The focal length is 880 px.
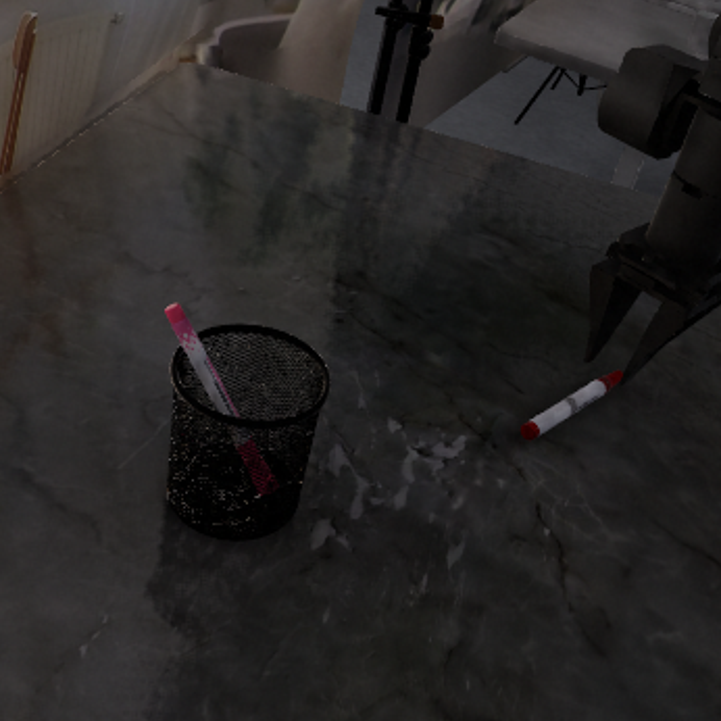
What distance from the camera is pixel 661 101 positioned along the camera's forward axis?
0.620 meters

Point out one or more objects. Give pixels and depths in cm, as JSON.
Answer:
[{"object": "pink white marker", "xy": [201, 361], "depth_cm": 49.9}, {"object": "black mesh pen cup", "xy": [199, 507], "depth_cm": 53.8}]

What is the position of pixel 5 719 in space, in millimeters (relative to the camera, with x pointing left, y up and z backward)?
(166, -168, -416)

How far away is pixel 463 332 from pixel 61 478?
0.360m

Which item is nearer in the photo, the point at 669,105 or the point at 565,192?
the point at 669,105

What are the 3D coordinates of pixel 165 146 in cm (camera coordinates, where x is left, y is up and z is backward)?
(20.1, 22.1, -92.8)

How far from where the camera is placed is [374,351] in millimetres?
711

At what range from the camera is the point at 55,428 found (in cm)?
57.4

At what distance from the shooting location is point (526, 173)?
1.067m

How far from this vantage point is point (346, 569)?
526 mm

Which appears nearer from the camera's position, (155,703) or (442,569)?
(155,703)

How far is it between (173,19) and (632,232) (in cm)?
61.9

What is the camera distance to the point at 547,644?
1.670 ft

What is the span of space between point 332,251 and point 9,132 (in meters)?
0.302

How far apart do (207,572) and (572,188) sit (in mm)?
729

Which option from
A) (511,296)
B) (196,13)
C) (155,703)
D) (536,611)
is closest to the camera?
(155,703)

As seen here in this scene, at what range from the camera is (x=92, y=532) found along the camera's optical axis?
51.3cm

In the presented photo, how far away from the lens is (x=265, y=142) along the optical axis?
98.6 centimetres
